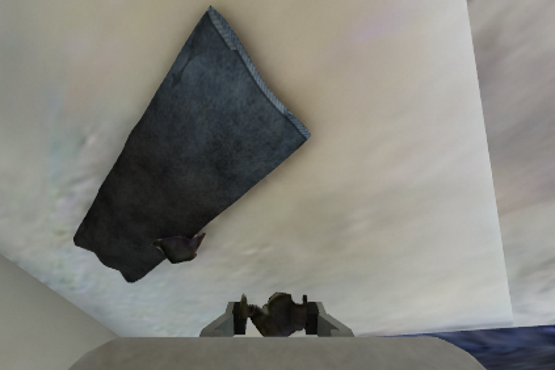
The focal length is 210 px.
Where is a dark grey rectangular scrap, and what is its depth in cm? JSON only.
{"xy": [221, 117], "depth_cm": 11.9}
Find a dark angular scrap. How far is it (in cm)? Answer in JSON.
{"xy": [290, 319], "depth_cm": 16.7}
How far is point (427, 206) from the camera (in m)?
0.14
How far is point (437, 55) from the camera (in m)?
0.10
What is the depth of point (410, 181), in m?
0.14
